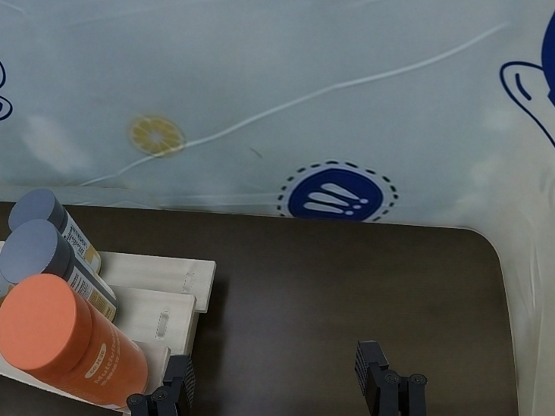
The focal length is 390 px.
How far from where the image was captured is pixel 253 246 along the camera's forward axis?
44.5 cm

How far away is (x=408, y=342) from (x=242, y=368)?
17.1 centimetres

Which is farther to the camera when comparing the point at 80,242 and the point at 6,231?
the point at 6,231

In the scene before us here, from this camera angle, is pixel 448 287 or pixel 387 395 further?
pixel 448 287

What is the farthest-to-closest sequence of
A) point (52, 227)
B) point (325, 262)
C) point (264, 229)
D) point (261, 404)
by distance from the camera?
1. point (264, 229)
2. point (325, 262)
3. point (261, 404)
4. point (52, 227)

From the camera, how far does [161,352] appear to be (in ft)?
0.83

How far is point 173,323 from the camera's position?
0.31 metres

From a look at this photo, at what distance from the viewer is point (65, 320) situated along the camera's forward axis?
159mm

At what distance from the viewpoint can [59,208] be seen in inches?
12.21

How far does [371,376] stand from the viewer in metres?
0.14

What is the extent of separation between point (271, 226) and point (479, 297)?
25.7 cm

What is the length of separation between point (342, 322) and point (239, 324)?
10.6 centimetres

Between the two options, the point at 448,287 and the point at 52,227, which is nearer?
the point at 52,227

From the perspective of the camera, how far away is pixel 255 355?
1.209 feet

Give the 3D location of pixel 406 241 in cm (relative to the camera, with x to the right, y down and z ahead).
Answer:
(15.1, 3.8, 44.0)

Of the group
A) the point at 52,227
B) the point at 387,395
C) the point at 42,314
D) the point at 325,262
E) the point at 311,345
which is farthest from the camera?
the point at 325,262

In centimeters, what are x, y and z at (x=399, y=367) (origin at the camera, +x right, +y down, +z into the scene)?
(12.1, 15.7, 35.3)

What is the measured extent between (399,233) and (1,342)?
40.9cm

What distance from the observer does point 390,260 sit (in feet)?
1.40

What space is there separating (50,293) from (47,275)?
0.037 ft

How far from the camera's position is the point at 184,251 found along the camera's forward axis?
0.45 meters

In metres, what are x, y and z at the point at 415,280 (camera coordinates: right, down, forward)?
(0.154, 0.080, 0.409)

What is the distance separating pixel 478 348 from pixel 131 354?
33.9 centimetres
